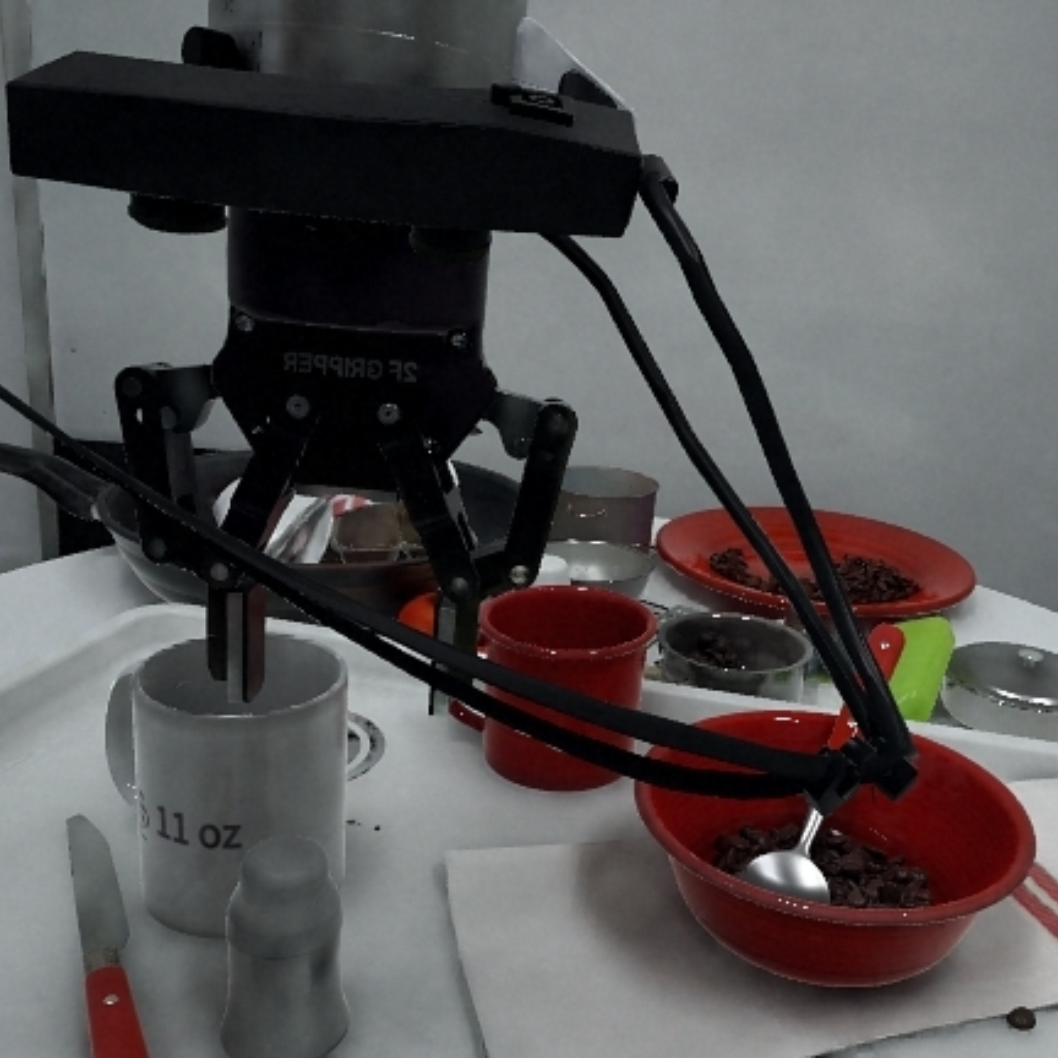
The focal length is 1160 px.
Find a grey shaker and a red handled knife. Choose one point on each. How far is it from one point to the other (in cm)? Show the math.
Grey shaker: pixel (280, 1007), depth ≈ 38.7 cm
Red handled knife: pixel (106, 929), depth ≈ 44.7 cm
Gap in the image plane ≈ 8.7 cm
Depth gap = 44.7 - 38.7 = 6.0 cm
Distance = sqrt(gap in the image plane^2 + depth gap^2) = sqrt(8.7^2 + 6.0^2) = 10.6 cm
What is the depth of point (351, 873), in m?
0.503
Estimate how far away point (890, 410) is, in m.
1.180
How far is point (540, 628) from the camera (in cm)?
63.7
